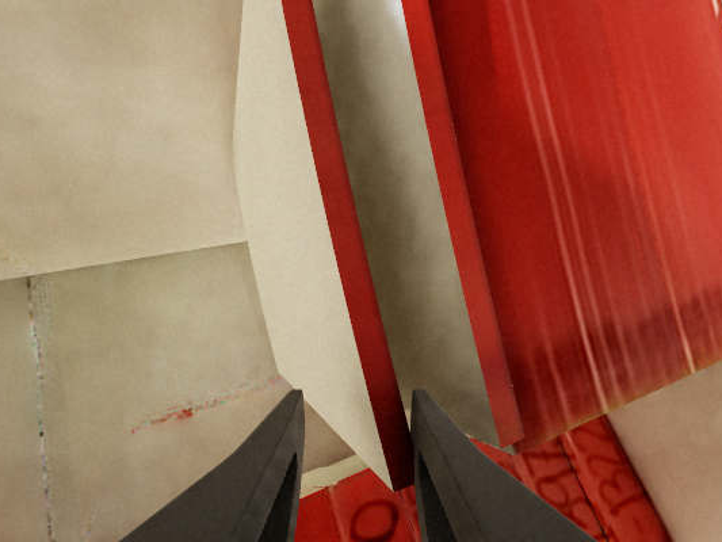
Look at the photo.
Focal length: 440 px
* **camera-to-point (426, 518) distance:** 9.3 cm.
* **distance camera to point (438, 21):** 11.9 cm.
* **farther object (point (719, 183) | point (461, 344)):** Point (719, 183).
